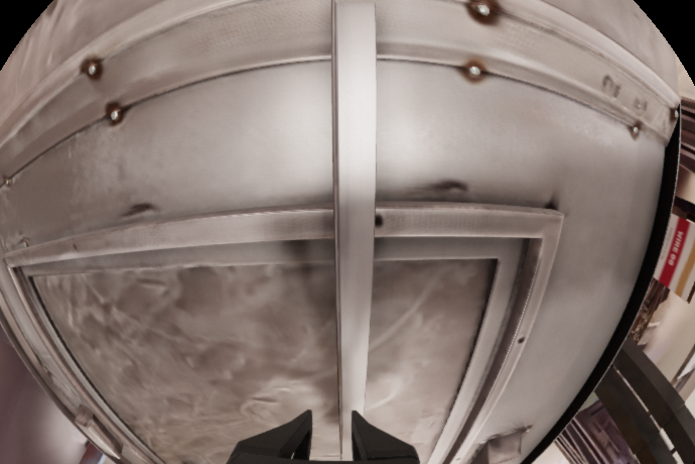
With the gripper as reference, the spot at pixel 199,348 sits to the left.
According to the wrist camera, the spot at pixel 199,348 sits relative to the claw's center line at 0.025 m up.
Measured from the fingertips in the gripper frame, the spot at pixel 405,340 lies 0.053 m to the right, 0.039 m up and 0.042 m forward.
Aligning the TCP with the spot at pixel 230,390 requires a shift to the left.
The approach depth from the fingertips to the spot at pixel 230,390 is about 0.067 m.
